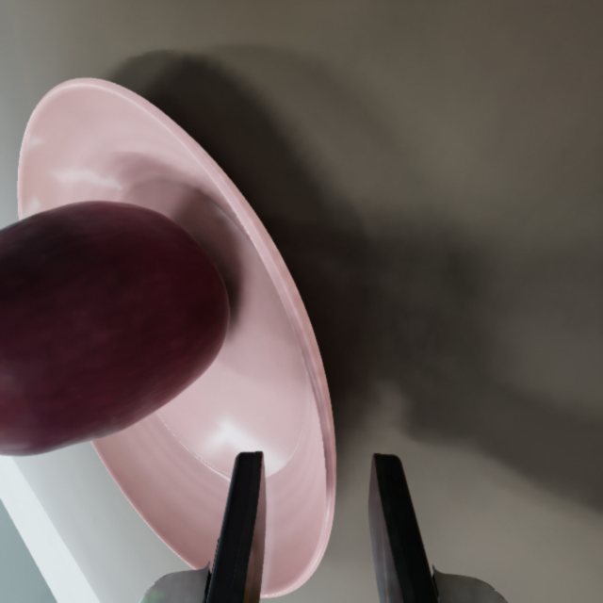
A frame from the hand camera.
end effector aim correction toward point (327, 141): right by 0.1 inches, up by 3.0 inches
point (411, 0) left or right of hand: right
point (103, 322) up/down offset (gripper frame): up by 1.5 inches
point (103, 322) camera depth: 3.8 inches
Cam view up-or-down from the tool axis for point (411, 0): up
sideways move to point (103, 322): left by 2.0 inches
